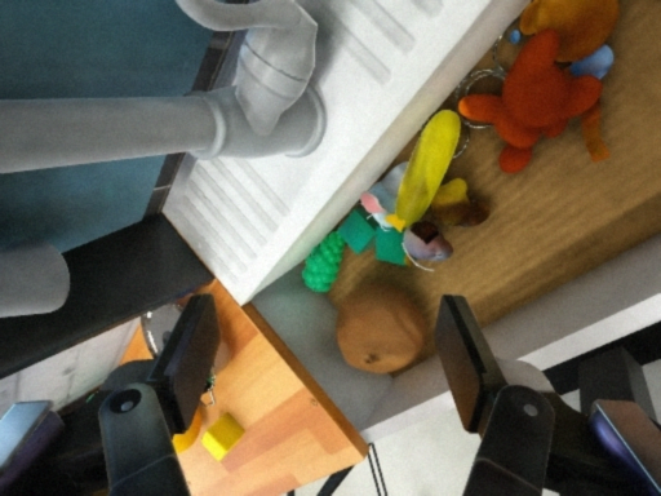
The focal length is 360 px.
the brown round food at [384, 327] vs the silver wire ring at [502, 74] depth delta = 5.9 cm
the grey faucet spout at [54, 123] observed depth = 11.2 cm
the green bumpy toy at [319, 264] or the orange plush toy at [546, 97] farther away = the green bumpy toy
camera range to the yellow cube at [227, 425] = 37.8 cm
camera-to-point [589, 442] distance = 7.9 cm
